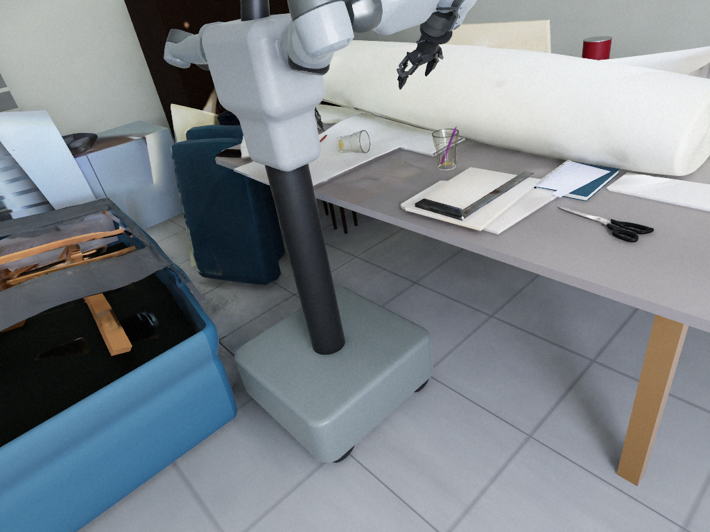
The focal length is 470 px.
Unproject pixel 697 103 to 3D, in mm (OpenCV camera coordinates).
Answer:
(869, -412, 1190)

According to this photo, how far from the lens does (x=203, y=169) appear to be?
2.496 metres

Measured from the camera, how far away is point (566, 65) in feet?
4.761

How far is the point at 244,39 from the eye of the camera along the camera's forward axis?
111.0 centimetres

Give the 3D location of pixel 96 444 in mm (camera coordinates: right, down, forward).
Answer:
(-807, 558, 1467)

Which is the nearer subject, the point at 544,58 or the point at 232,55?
the point at 232,55

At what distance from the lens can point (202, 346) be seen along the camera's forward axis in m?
1.589

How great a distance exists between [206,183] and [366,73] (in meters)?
1.060

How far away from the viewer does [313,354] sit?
5.788 feet

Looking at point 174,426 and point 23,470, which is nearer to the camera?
point 23,470

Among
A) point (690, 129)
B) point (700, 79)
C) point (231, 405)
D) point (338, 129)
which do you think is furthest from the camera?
point (338, 129)

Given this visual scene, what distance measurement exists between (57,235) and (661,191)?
111.52 inches

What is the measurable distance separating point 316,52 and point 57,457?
1385 mm

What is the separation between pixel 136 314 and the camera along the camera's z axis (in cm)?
214.9

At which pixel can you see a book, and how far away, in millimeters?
(582,190), 1288 millimeters

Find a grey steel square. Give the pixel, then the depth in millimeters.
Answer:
(428,206), 1312 millimeters

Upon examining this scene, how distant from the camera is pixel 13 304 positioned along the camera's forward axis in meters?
1.835

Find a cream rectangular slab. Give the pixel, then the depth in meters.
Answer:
(462,190), 1.391 meters

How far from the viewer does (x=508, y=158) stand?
1.602m

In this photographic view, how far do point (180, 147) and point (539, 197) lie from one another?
195.5 cm

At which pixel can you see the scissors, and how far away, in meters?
[616,229], 1.107 meters
